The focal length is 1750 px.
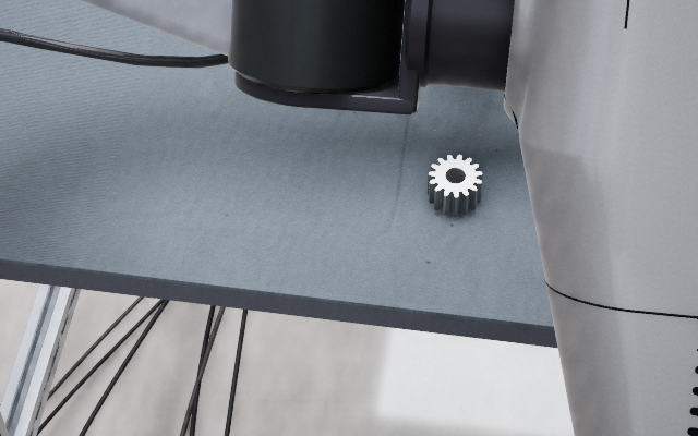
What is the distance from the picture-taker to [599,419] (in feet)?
2.729

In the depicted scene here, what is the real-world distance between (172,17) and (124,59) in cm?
6.9

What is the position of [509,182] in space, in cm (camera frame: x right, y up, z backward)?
(12.6, 2.8, -137.3)

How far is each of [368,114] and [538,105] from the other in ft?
1.979

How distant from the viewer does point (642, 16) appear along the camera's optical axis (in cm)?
78.0

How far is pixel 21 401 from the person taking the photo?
6.555 feet

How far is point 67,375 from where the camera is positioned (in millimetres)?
2310

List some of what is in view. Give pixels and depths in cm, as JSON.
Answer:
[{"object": "gear", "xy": [449, 177], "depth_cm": 135.8}]

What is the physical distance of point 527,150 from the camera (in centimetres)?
82.9

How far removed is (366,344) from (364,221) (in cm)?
99.7

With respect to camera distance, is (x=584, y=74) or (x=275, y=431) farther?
(x=275, y=431)

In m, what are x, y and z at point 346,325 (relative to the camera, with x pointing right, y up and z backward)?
(-0.004, -0.145, -2.355)

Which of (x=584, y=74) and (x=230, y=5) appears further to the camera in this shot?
(x=230, y=5)

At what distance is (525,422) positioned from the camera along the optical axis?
2.264m

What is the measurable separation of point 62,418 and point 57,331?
0.900 feet

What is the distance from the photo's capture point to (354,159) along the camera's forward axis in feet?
4.557

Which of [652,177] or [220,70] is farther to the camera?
[220,70]

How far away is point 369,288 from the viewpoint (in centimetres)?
131.7
